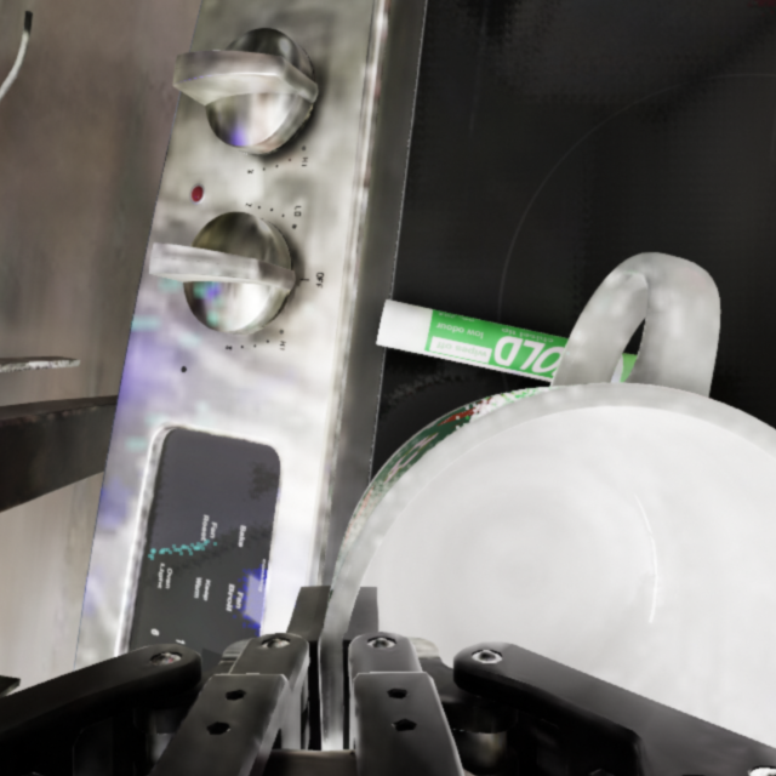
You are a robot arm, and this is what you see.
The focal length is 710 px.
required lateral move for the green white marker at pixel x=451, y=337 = Right.
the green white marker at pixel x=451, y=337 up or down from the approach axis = Up.
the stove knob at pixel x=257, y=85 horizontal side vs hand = Left.
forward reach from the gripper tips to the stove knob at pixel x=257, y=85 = 11 cm.
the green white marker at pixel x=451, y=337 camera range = 27 cm.
